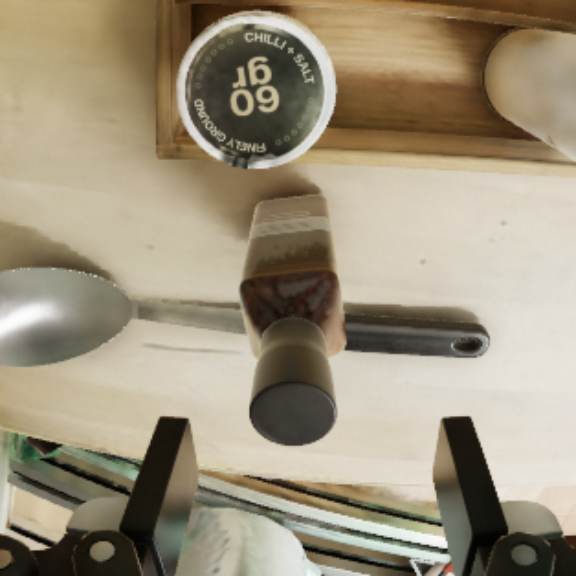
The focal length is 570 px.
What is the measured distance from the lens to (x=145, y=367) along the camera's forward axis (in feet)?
1.14

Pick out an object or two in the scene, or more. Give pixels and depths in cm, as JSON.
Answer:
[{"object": "black handled spoon", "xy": [39, 329], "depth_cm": 31.8}]

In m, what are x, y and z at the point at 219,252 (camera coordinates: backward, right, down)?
(-0.309, -0.038, -0.019)

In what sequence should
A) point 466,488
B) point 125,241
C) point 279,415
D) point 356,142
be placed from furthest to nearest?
point 125,241 > point 356,142 > point 279,415 > point 466,488

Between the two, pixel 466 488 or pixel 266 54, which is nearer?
pixel 466 488

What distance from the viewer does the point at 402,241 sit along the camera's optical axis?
0.30m

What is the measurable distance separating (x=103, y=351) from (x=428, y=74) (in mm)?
250

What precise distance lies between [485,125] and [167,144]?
0.15m

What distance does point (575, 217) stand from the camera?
0.29m

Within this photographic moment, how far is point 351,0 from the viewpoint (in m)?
0.20

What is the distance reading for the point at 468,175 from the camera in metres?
0.28

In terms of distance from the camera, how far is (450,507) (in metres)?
0.12

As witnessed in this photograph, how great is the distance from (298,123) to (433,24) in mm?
112

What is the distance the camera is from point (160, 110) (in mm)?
223

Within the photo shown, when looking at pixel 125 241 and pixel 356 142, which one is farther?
pixel 125 241

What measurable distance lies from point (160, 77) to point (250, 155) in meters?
0.06

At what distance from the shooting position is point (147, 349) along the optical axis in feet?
1.12

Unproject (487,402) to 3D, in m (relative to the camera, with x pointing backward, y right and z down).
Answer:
(-0.359, 0.131, 0.079)
